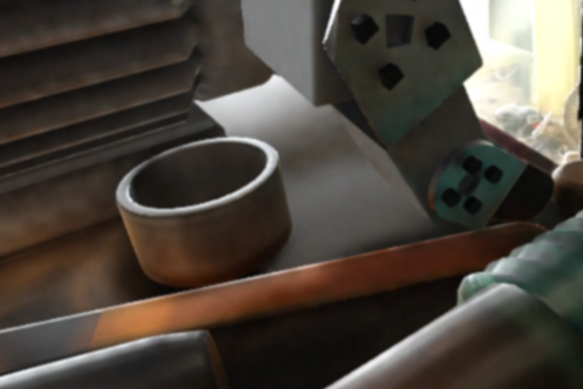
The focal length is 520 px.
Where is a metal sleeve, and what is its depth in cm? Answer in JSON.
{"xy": [233, 188], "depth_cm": 18.0}
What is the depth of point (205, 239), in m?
0.137
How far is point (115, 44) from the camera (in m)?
0.151
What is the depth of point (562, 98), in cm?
181.7
